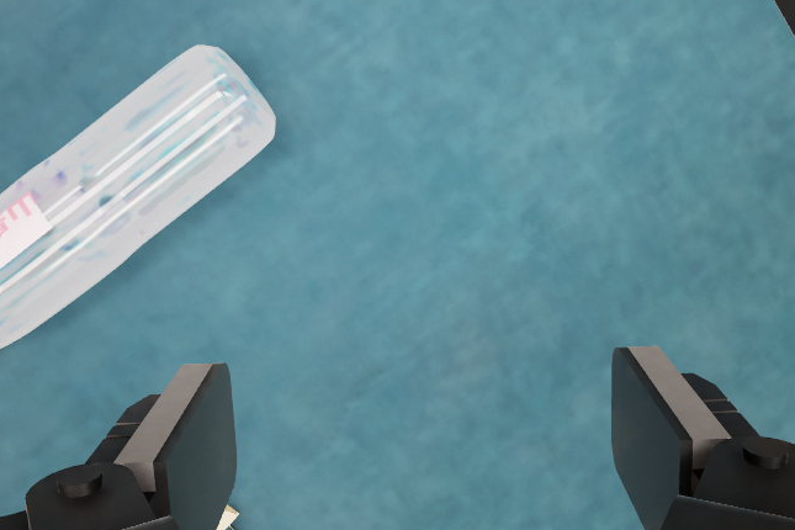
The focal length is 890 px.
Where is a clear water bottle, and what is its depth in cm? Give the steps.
Position in the image: (184, 114)
Edge pixels: (55, 153), (132, 252)
Size in pixels = sqrt((132 - 55)^2 + (252 - 153)^2) = 125 px
Real size: about 5.1 cm
Depth = focal length * real size / size in pixels = 890 * 5.1 / 125 = 36.3 cm
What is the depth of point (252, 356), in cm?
42.2
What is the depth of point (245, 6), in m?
0.395
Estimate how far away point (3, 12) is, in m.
0.390
